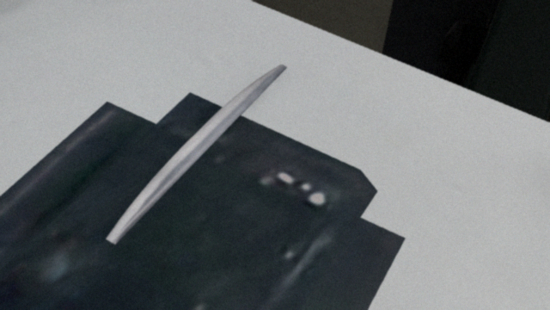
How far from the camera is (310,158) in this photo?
29.4cm

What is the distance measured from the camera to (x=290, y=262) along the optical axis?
257 mm

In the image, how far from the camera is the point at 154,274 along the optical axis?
0.25 metres

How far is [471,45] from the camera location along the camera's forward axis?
2.865 ft

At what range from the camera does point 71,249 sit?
0.842 ft

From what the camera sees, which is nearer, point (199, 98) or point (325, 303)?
point (325, 303)

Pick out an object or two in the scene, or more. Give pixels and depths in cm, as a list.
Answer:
- light grey strip [174,165]: 28.5 cm

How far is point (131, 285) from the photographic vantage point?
24.7cm

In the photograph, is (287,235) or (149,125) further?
(149,125)

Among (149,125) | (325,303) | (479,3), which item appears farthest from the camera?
(479,3)

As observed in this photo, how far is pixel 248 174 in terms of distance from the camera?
286 millimetres

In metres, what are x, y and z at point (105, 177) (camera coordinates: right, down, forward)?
(-0.075, 0.010, 0.281)

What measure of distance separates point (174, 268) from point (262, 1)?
1.44 meters

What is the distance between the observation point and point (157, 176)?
28.2cm

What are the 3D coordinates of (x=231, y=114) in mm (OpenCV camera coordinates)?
(-21, -19, 308)

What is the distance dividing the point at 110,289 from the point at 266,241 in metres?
0.06

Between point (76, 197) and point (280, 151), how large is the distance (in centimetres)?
9.3
